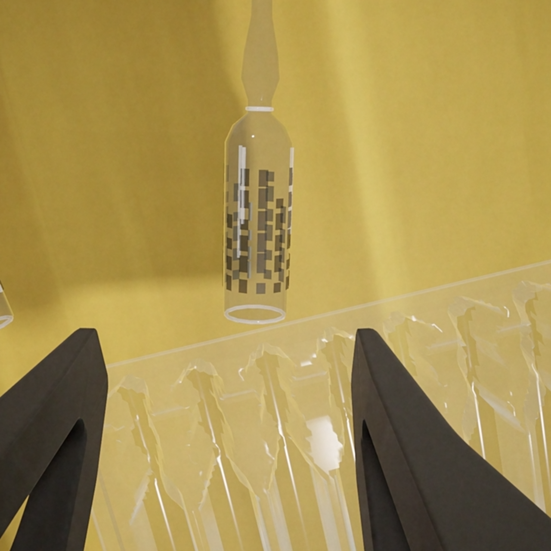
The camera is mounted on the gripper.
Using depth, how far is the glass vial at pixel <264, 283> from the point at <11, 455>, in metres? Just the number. 0.090
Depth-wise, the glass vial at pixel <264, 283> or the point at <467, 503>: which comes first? point at <467, 503>
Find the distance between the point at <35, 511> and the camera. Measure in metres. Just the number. 0.098
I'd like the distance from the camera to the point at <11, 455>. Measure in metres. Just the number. 0.077
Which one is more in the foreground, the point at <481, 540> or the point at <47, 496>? point at <481, 540>
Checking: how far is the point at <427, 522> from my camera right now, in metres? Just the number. 0.065
